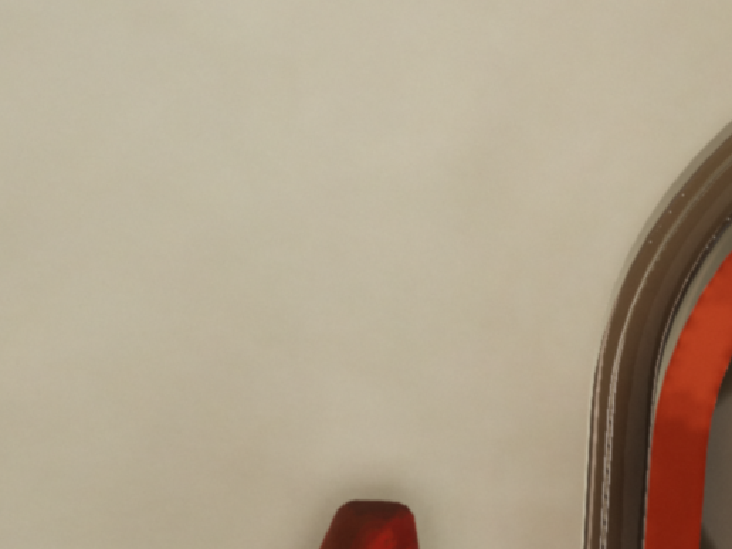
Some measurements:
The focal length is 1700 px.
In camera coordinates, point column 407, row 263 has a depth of 17 cm.
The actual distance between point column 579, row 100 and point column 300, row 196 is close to 3 cm.
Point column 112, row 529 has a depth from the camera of 18 cm.
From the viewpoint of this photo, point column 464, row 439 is 18 cm away.
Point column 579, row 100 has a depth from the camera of 17 cm.
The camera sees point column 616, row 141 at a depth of 17 cm.
